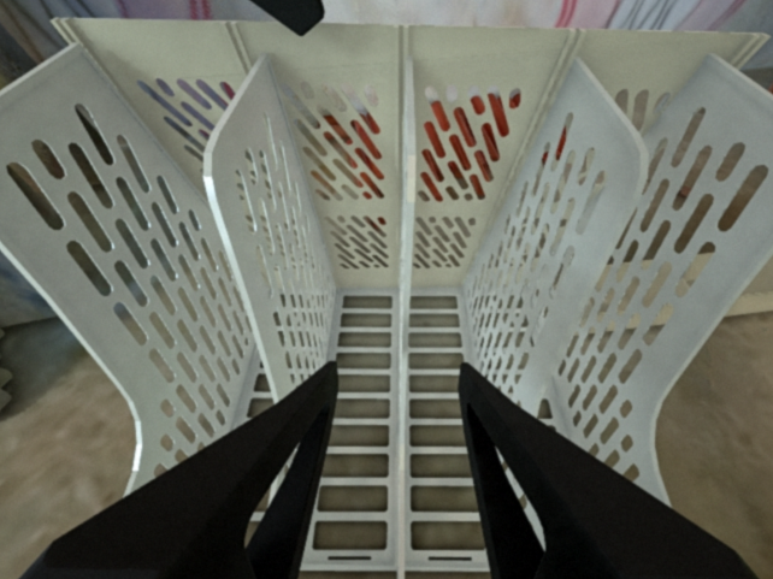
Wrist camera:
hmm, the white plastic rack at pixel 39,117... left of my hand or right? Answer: Left
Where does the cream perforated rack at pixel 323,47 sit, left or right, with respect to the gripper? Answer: Left
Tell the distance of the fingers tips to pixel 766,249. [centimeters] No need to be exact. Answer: 16 centimeters
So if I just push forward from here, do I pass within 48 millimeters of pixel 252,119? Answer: No
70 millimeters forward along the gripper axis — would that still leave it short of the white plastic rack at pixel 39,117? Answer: No
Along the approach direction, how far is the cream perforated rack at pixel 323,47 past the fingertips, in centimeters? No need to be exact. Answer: 8 centimeters
